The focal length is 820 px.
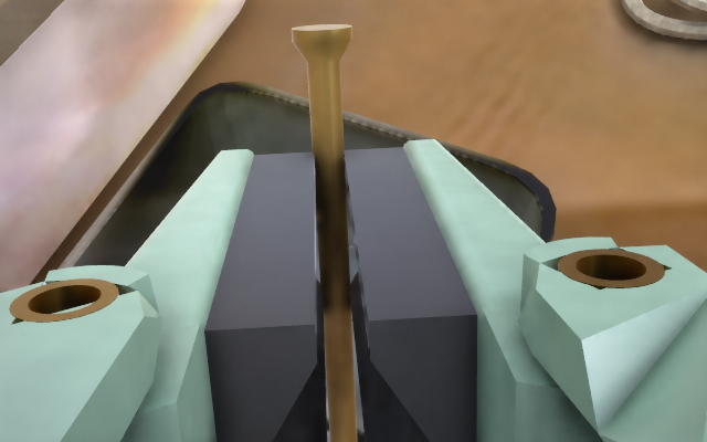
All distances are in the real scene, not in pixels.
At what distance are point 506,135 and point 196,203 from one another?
0.154 meters

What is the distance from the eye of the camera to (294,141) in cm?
17.9

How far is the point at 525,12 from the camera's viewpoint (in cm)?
25.0

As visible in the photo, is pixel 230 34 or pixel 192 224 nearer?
pixel 192 224

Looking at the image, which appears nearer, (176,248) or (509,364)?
(509,364)

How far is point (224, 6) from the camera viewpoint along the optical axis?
0.234 meters

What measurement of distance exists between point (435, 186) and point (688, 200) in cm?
14.7

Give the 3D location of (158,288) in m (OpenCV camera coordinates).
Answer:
(-0.014, 0.005, 0.060)

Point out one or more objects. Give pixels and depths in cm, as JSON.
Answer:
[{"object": "white string", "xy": [686, 32], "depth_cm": 23.8}, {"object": "brass screw", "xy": [324, 127], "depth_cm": 9.9}]

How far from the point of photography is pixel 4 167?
156mm

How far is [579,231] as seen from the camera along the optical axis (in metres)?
0.203

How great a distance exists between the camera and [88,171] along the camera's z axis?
0.644ft

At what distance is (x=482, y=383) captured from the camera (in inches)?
2.19

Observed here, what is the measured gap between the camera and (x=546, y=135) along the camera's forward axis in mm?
221

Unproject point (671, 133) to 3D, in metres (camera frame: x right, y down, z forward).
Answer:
(0.086, -0.024, 0.222)

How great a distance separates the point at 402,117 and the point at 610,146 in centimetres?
5.6

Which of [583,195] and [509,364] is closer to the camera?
[509,364]

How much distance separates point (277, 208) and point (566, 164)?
15.0 centimetres
